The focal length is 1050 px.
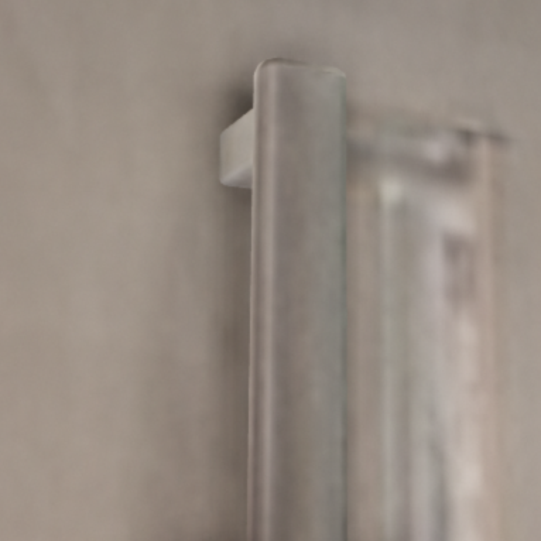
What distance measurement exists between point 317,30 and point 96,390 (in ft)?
0.21

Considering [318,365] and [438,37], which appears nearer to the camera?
[318,365]

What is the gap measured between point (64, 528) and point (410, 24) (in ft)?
0.30

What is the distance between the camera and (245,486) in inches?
5.60

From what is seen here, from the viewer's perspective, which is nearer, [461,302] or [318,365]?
[318,365]

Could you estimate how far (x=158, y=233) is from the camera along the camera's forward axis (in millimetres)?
143

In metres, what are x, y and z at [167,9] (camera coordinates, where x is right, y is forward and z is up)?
(-0.015, 0.149, 0.037)

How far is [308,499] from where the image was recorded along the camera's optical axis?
0.12 meters

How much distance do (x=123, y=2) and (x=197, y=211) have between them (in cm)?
3.1

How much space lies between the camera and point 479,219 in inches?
6.49

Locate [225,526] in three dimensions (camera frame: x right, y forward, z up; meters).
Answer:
(-0.006, 0.140, -0.034)

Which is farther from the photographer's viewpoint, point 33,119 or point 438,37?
point 438,37

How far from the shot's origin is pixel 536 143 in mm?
172

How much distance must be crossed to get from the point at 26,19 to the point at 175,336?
0.155ft

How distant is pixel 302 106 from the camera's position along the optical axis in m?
0.13

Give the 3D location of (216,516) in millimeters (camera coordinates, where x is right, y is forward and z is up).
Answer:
(-7, 140, -33)

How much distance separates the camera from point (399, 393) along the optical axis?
0.15 metres

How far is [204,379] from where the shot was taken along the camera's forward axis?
142 mm

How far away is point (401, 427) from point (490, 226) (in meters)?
0.04

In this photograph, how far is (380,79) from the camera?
16.2 centimetres
